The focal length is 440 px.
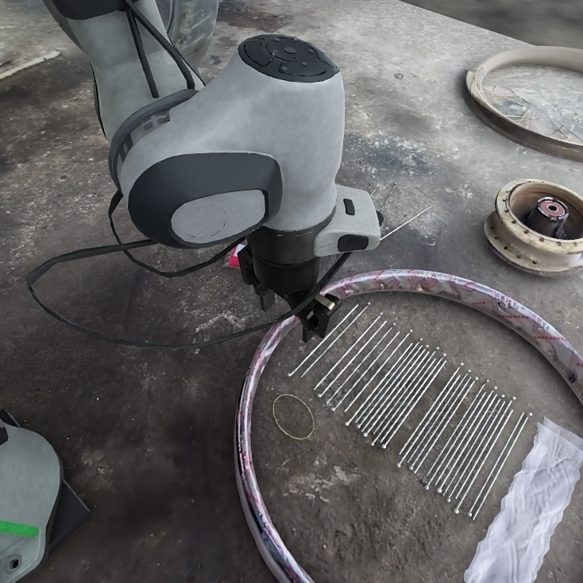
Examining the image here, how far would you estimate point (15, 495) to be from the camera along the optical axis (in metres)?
0.389

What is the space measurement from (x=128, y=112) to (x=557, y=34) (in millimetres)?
1490

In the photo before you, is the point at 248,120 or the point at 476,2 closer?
the point at 248,120

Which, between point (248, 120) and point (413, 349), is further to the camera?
point (413, 349)

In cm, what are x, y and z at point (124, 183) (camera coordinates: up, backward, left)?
(7.6, -30.6, 11.7)

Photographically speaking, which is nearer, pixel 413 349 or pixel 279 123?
pixel 279 123

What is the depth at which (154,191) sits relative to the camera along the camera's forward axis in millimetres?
289

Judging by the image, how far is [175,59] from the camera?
30.4 centimetres

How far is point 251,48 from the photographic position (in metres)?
0.291

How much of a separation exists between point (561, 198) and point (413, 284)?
312 mm

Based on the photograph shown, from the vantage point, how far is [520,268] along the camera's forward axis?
27.27 inches

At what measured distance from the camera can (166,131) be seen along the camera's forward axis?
0.292m

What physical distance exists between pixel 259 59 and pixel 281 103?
0.101 feet

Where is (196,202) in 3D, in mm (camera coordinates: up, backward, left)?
(60, -295, 64)

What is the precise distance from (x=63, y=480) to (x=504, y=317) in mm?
593

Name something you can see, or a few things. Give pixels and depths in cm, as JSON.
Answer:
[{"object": "beige wheel hub", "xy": [528, 218], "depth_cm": 70.9}]

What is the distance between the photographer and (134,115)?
0.999 ft

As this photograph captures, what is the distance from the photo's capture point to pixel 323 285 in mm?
470
